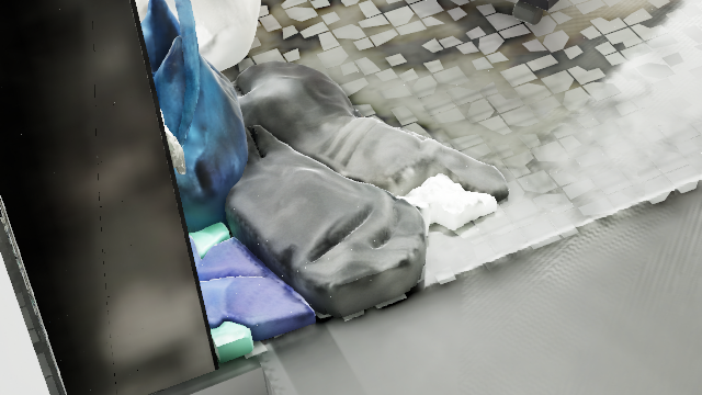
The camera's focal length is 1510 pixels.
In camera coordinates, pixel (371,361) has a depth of 210 cm.
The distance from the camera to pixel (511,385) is 204 cm.
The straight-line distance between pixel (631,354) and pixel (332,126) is 60 cm.
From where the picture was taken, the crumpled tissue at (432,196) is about 226 cm away.
